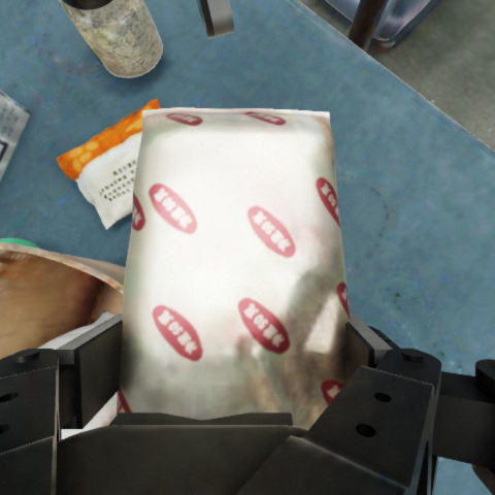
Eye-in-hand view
How far do I need to slide sideways to line up with the jar at pixel x=116, y=32?
a: right 0.132 m
b: left 0.132 m
b
How far must the end effector move forward until its tips are level with the jar at pixel x=116, y=32?
a: 0.174 m
b: 0.078 m
c: 0.259 m
d: 0.117 m
a
vertical offset, wrist-cam image, gripper line to the jar at pixel x=116, y=32
a: up 0.232 m
b: down 0.232 m
a
